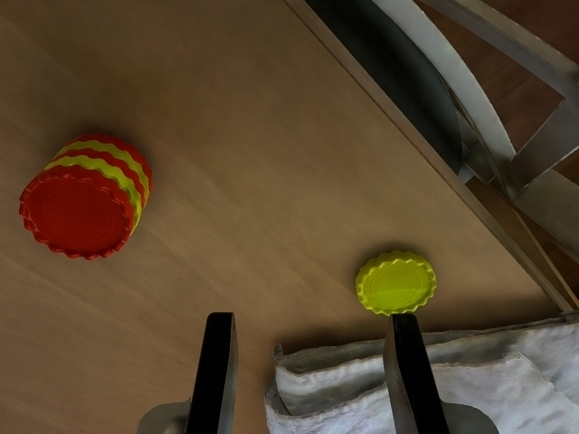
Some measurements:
Q1. how far away is the red disc near <105, 221> from the camera in this shot
Report lengths in mm.
A1. 144

Q2. Would you say the yellow disc near <384, 293> sits under 100 millimeters away from the camera?
A2. nope

Q3. Work out how much farther point <548, 297> lies from the camera than point <352, 189> does. Report lengths in mm.
A3. 36

Q4. Which is further off, point <245, 28> or point <383, 324>?
A4. point <383, 324>

Q5. Ranking point <166, 4> and point <406, 178> by distance from the camera, which comes out farther?
A5. point <406, 178>

Q6. please estimate depth for point <555, 66>
Report lengths in mm.
A6. 221

Q7. Please determine how far apart the red disc near <105, 221> and the yellow disc near <384, 293> are. Report lengths in mm.
A7. 114

